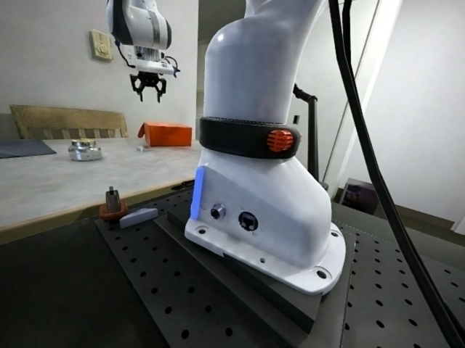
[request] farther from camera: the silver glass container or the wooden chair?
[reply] the wooden chair
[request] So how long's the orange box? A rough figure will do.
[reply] about 0.31 m
